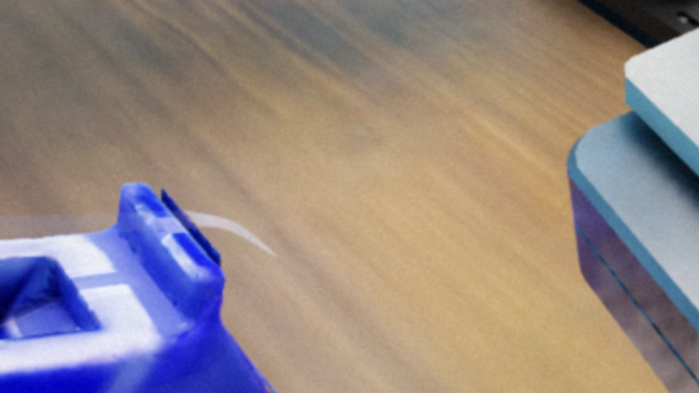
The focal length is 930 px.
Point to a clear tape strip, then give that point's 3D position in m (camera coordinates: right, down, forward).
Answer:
[204, 219], at (-0.038, 0.006, 0.244)

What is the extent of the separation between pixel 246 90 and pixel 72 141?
79 millimetres

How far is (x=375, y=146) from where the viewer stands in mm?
380

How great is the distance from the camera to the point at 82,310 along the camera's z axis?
23.2 cm

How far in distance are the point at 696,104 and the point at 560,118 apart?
300 mm

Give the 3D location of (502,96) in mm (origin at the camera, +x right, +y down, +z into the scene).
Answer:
(68, -45, 417)

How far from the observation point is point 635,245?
0.363 feet

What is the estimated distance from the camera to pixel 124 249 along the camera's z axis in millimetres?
249

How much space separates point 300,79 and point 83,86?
0.093 meters

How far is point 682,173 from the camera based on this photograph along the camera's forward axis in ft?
0.380

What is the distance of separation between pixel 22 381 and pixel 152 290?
0.045 m

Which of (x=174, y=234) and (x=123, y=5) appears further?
(x=123, y=5)

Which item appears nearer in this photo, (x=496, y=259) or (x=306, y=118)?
(x=496, y=259)

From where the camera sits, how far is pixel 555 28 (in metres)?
0.471

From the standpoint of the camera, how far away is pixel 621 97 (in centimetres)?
42.4

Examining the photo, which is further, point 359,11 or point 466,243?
point 359,11

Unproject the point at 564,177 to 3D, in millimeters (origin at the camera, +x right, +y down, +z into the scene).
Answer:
(86, -8, 373)

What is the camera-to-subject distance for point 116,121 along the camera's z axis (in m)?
0.379
